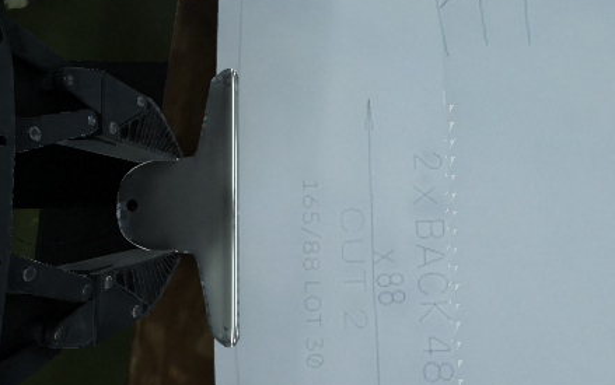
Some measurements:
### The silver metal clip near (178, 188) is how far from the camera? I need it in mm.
177mm.

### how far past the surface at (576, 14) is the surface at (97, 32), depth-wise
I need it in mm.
898mm.

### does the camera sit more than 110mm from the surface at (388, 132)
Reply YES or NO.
YES.

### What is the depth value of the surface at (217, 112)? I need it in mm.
179mm.

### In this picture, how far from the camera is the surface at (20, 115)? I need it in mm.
95mm.

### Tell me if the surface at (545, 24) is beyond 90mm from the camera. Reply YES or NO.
YES.

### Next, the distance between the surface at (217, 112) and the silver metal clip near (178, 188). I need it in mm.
45mm.

